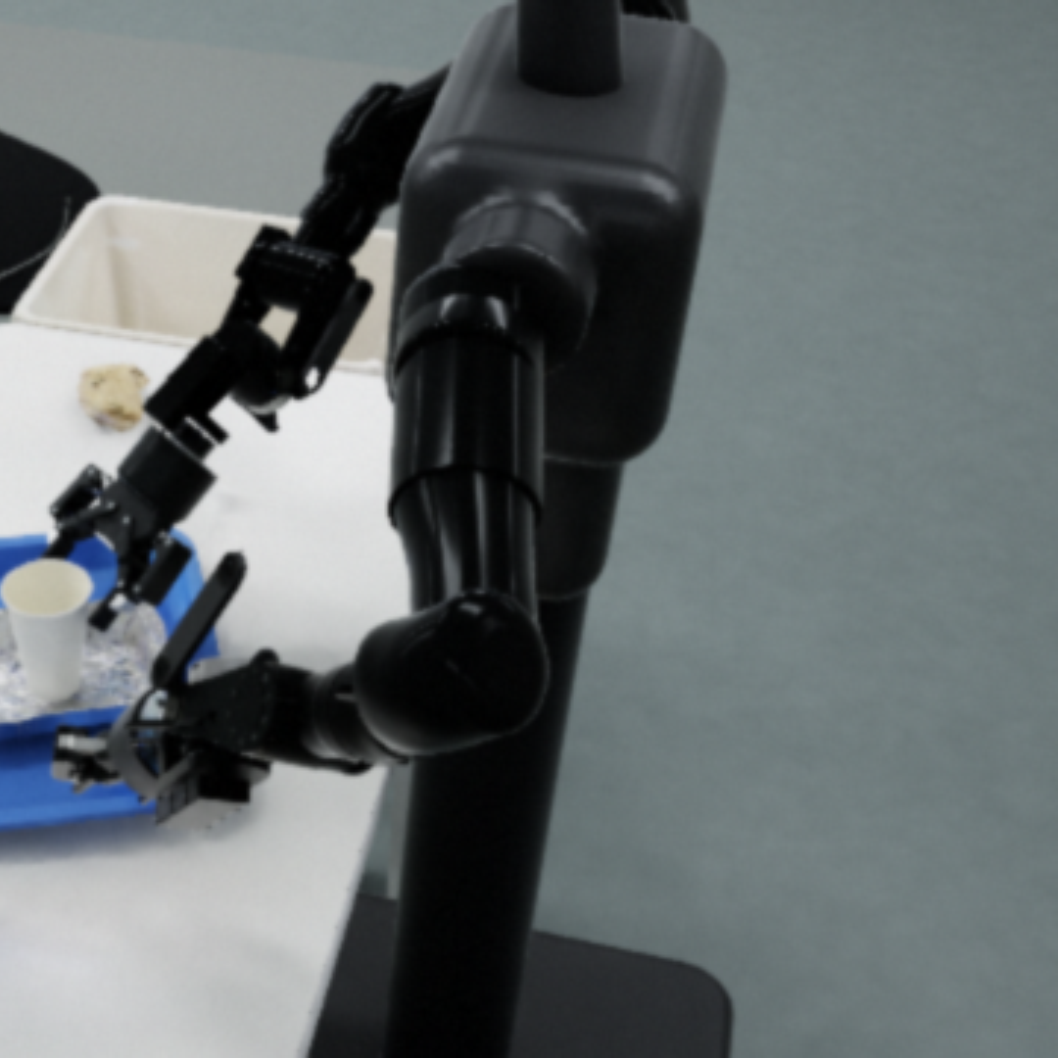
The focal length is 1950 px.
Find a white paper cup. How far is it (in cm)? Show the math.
Pixel: (63, 609)
Endpoints: (38, 561), (76, 690)
Apparent size = sqrt((76 - 38)**2 + (690 - 561)**2) = 134 px
Physical size ~ 12.0 cm
Distance from the camera = focal length * physical size / apparent size = 1950 * 12.0 / 134 = 174.6 cm
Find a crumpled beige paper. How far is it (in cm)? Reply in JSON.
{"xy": [107, 395], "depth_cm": 205.3}
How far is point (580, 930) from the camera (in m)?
2.498
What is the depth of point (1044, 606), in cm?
302.8
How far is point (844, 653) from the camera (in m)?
2.935
